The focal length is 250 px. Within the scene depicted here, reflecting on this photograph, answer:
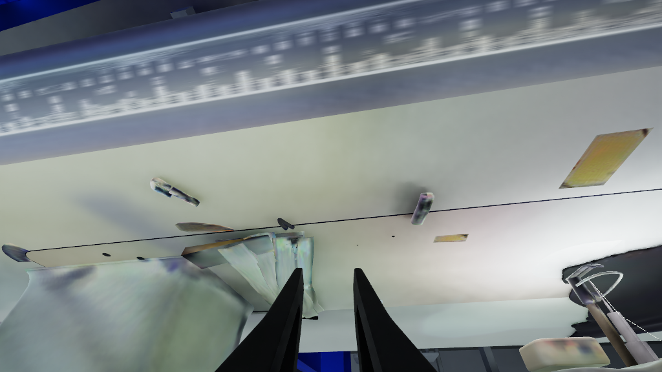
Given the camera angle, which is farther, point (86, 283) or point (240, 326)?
point (240, 326)

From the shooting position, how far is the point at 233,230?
0.172 m

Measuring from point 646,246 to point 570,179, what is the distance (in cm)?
12.9

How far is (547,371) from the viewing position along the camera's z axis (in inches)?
6.58

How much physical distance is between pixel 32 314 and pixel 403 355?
11.44 inches

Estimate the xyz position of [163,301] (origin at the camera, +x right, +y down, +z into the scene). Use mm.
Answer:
(-124, 86, 182)

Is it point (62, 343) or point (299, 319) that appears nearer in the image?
point (299, 319)

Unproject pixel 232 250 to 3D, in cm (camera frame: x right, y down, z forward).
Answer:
(-6.8, 4.5, 16.9)

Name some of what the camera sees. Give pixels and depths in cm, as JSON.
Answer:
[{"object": "small metallic hooked rod", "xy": [183, 195], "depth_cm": 14.0}]

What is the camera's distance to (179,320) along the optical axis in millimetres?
180

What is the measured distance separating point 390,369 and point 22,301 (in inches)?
12.20

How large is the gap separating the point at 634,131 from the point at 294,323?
0.175m

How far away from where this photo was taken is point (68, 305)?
194 millimetres

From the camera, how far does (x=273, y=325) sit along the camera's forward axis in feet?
0.248

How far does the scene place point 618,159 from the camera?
0.125 m

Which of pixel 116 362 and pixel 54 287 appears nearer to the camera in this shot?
pixel 116 362

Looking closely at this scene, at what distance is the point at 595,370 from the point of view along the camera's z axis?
0.451ft

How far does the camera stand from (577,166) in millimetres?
128
